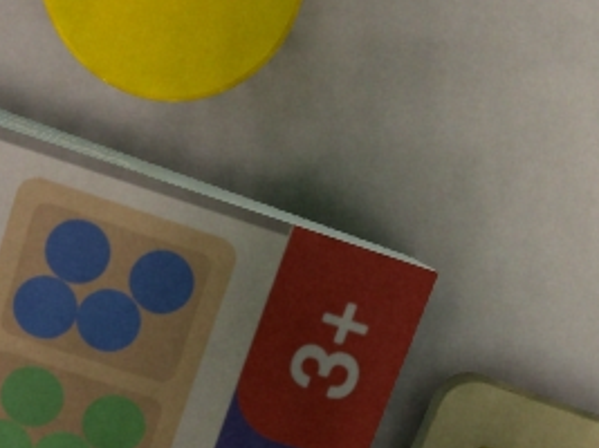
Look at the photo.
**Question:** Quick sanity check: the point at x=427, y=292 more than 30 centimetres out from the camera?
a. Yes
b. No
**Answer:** b

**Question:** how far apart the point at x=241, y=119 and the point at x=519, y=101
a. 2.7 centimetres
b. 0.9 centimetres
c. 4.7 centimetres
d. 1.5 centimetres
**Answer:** c

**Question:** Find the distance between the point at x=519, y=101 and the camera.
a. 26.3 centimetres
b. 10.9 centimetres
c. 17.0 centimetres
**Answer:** c

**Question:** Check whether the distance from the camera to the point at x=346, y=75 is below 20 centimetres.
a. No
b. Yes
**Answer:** b

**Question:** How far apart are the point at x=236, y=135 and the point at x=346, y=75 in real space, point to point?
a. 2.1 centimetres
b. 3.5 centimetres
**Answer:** a

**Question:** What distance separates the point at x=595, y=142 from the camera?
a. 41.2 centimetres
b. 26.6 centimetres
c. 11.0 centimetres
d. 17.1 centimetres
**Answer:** d

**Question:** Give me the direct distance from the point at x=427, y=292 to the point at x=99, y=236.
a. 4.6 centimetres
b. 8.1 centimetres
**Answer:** a

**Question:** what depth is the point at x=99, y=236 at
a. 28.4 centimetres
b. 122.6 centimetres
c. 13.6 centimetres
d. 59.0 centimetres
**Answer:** c

